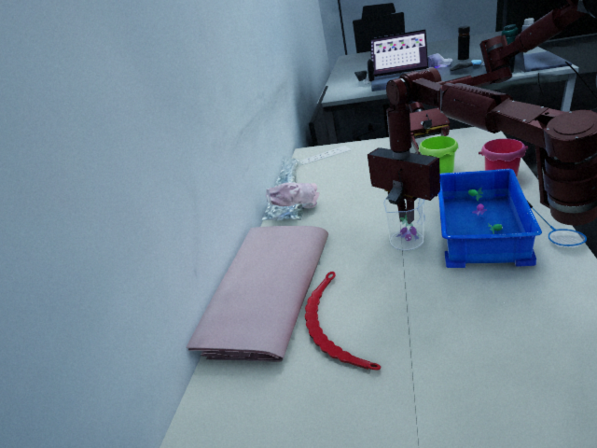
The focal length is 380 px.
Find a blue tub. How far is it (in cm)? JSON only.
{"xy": [503, 248], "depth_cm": 80.1}
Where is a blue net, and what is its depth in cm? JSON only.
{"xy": [557, 235], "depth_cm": 86.6}
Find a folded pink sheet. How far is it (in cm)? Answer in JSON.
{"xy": [270, 253], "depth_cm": 91.3}
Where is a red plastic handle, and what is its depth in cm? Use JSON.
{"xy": [312, 317], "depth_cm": 77.1}
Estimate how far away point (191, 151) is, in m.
0.781
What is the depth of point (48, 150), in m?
0.458
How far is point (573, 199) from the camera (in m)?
0.514
